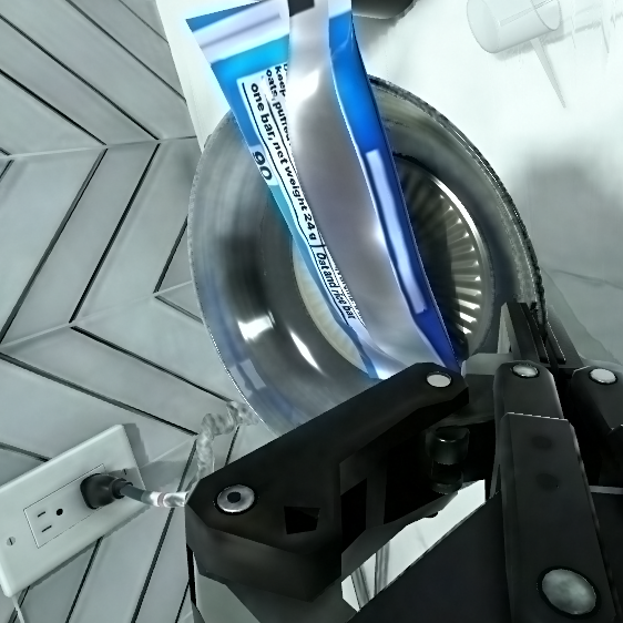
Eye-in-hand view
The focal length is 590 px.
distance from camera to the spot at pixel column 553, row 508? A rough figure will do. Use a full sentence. In camera coordinates, the spot at pixel column 553, row 508 has a depth of 8 centimeters.
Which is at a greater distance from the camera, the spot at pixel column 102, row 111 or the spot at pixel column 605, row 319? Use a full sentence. Of the spot at pixel column 102, row 111 and the spot at pixel column 605, row 319, the one sitting further away is the spot at pixel column 102, row 111.
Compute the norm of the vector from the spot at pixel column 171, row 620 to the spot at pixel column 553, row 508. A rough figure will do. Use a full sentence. The distance separating the spot at pixel column 171, row 620 and the spot at pixel column 553, row 508 is roughly 59 centimeters.
